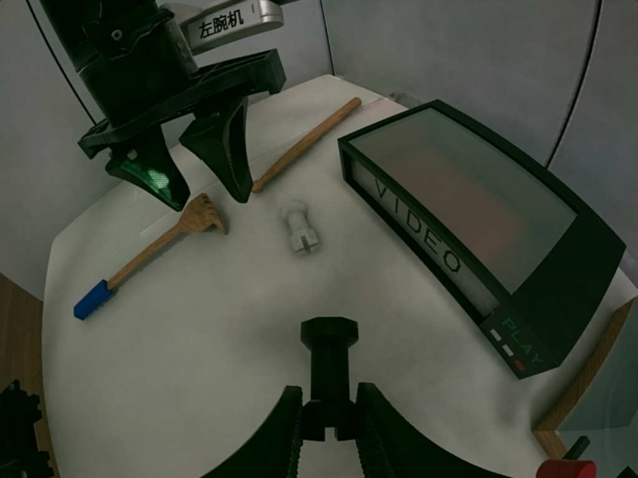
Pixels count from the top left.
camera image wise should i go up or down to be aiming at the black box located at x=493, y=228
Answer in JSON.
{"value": "up"}
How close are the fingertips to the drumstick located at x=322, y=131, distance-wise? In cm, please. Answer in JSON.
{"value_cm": 29.0}
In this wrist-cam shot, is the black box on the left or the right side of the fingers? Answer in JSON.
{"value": "right"}
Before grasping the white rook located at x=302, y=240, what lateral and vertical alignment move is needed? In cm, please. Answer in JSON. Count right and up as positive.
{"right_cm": -1.7, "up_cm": 4.4}
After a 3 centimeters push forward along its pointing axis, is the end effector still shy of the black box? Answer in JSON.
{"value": true}
